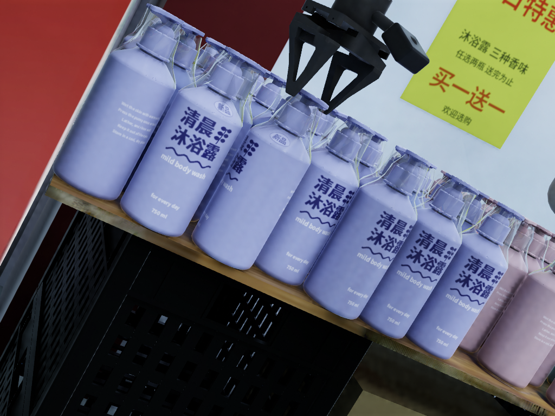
Estimate how far from the lens the pink pump bottle at 515,345 is.
Answer: The camera sees the pink pump bottle at 515,345 at a depth of 1024 millimetres.
Roughly how much farther back than the point at 395,47 is the point at 354,391?
Answer: The depth gap between the point at 395,47 and the farther point at 354,391 is 345 millimetres.
what is distance between the point at 147,292 and the purple pump bottle at 271,174
Answer: The segment joining the point at 147,292 and the purple pump bottle at 271,174 has a length of 205 millimetres.
How far from the point at 44,344 is the pink pump bottle at 515,345?
Answer: The pink pump bottle at 515,345 and the point at 44,344 are 668 millimetres apart.
Judging by depth only, is the purple pump bottle at 271,174 nearer to the viewer than the point at 542,407? Write 1 for yes and 0 for no.
Answer: 1
Looking at this photo, what's the depth of the point at 421,43?
Answer: Looking through the camera, the point at 421,43 is about 1572 millimetres away.
